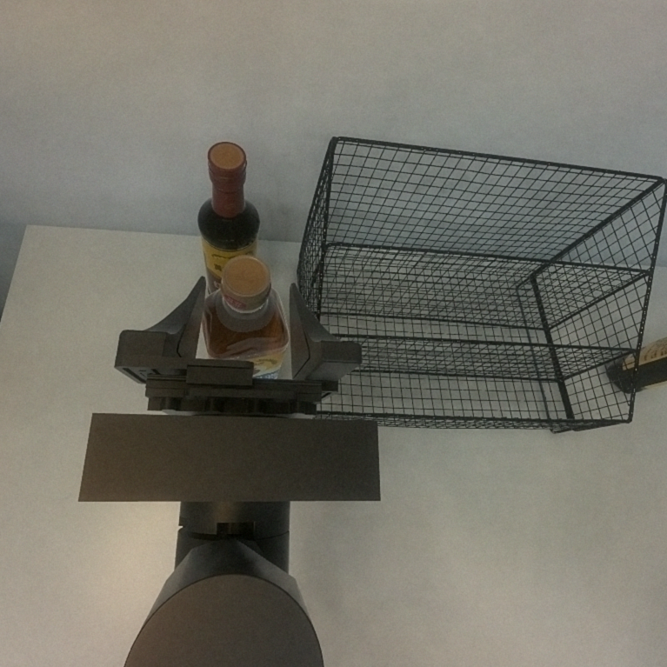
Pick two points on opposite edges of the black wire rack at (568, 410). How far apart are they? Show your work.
Actual span ≈ 28.1 cm
Edge pixels: (458, 428), (491, 154)
Span in the image = √((491 - 458)² + (428 - 154)²) = 276 px
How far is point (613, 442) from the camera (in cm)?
55.1
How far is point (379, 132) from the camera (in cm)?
41.7
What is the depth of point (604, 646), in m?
0.46
